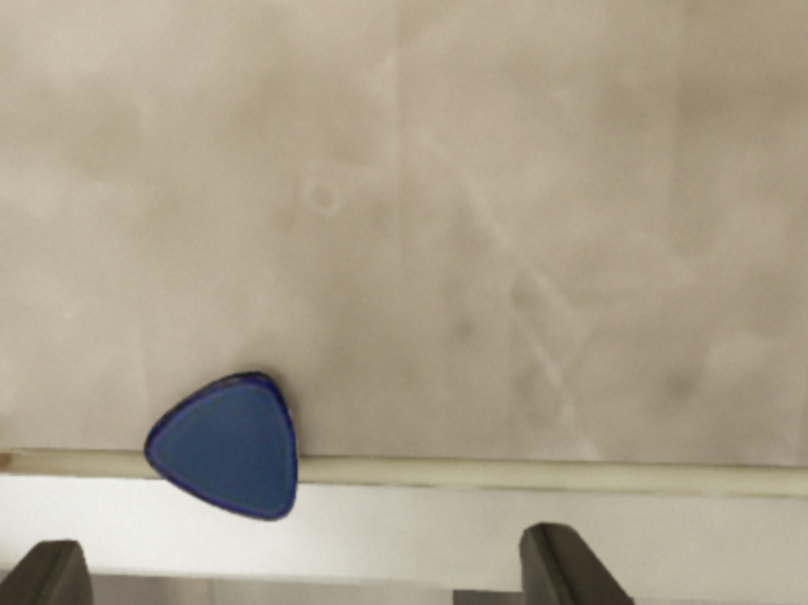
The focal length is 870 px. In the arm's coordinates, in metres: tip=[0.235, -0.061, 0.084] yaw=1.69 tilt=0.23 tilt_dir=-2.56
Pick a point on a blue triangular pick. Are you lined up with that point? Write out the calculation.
Blue triangular pick: pixel (213, 431)
Going straight down, the gripper lands at: (337, 341)
Offset right in the picture: about -0.023 m
Offset up in the picture: about -0.017 m
Picture right, in the arm's axes = (cos(yaw), sin(yaw)) = (cos(1.69), sin(1.69)) = (-0.119, 0.993)
Picture up, in the arm's axes = (-sin(yaw), cos(yaw)) = (-0.993, -0.119)
Move = offset right * picture right + offset up * picture up = -0.023 * (-0.119, 0.993) + (-0.017) * (-0.993, -0.119) = (0.020, -0.021) m
Goal = tip + move = (0.235, -0.061) + (0.020, -0.021) = (0.255, -0.082) m
Distance to move = sqrt(0.020^2 + (-0.021)^2) = 0.029 m
Lined up (within 0.02 m)? 0.029 >= 0.02, so no
